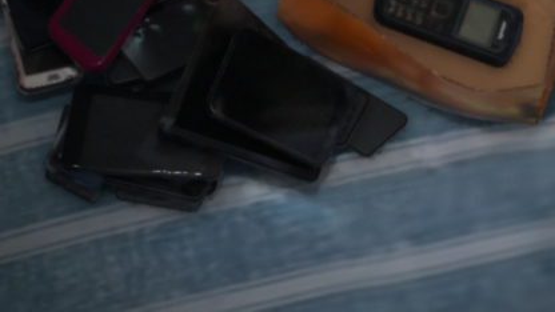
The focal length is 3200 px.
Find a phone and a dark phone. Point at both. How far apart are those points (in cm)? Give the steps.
Phone: pixel (263, 107), depth ≈ 217.9 cm
Dark phone: pixel (108, 143), depth ≈ 217.7 cm
Gap in the image plane ≈ 10.8 cm
Depth gap = 217.9 − 217.7 = 0.2 cm
Straight-line distance = √(gap in the image plane² + depth gap²) = √(10.8² + 0.2²) = 10.8 cm
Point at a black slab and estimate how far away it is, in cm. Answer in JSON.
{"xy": [183, 127], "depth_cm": 216.9}
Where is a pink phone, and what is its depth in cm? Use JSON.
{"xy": [99, 7], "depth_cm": 218.3}
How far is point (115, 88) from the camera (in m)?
2.191
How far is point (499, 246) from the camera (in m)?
2.212
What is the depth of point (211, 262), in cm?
219.0
